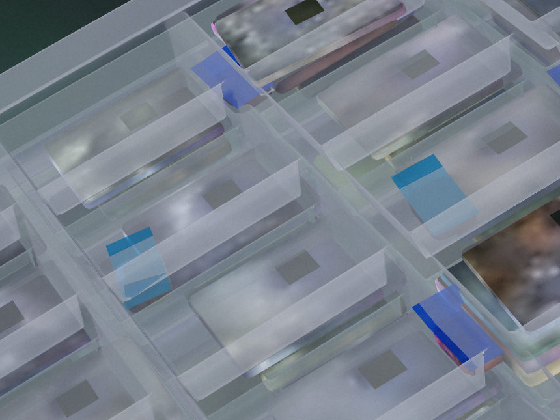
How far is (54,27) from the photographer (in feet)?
1.962

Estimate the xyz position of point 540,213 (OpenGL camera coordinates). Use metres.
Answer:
(0.049, -0.001, -0.417)

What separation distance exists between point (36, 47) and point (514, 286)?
0.225 m

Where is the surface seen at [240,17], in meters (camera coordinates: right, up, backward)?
(-0.009, 0.044, -0.499)

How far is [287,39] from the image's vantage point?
0.486 metres

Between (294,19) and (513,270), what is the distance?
0.107 m

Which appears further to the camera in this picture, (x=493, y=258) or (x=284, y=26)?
(x=284, y=26)

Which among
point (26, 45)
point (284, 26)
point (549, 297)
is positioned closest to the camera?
point (549, 297)

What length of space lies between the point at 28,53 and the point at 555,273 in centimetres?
22.9

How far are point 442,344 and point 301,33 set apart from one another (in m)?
0.108

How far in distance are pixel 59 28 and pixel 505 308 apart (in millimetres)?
230

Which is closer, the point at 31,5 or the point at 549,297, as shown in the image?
the point at 549,297

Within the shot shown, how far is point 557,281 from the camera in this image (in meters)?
0.402

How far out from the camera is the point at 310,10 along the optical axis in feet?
1.613

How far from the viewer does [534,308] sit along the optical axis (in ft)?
1.307

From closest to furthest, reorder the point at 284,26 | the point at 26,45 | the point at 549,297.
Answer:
the point at 549,297, the point at 284,26, the point at 26,45

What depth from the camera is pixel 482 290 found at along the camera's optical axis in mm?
408

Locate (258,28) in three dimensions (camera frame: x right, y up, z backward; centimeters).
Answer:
(-0.5, 4.0, -49.3)

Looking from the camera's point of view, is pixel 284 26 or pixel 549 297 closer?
pixel 549 297

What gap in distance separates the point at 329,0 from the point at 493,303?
0.366ft

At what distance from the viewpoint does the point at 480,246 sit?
1.364 ft

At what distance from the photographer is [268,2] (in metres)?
0.499

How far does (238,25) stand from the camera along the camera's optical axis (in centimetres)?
49.7
